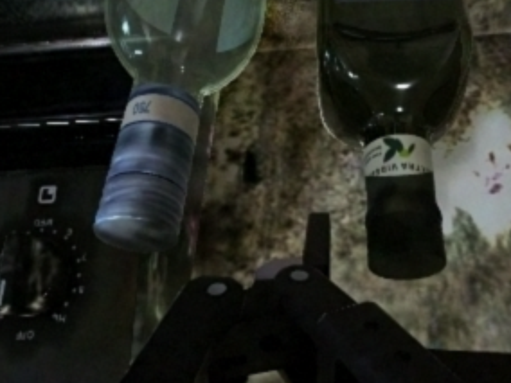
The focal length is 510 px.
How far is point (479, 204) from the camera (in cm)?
40.2
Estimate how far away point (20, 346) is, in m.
0.301
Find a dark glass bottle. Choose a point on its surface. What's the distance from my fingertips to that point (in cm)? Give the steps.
Where the fingertips would meet: pixel (431, 232), depth ≈ 16.9 cm
Dark glass bottle: pixel (380, 53), depth ≈ 22.2 cm
Forward = object depth − fingertip depth = 22.2 − 16.9 = 5.3 cm
Right of the fingertips ≈ -1.0 cm
Down from the fingertips ≈ -7.1 cm
Distance = √(forward² + right² + down²) = √(5.3² + (-1.0)² + (-7.1)²) = 8.9 cm
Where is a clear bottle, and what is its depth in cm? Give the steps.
Location: (206, 0)
Opposite edges: (110, 37), (255, 52)
Size in pixels = √((255 − 110)² + (52 − 37)²) = 146 px
Real size ≈ 6.5 cm
Depth = focal length × real size / size in pixels = 510 × 6.5 / 146 = 22.7 cm
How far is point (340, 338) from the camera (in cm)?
9.0
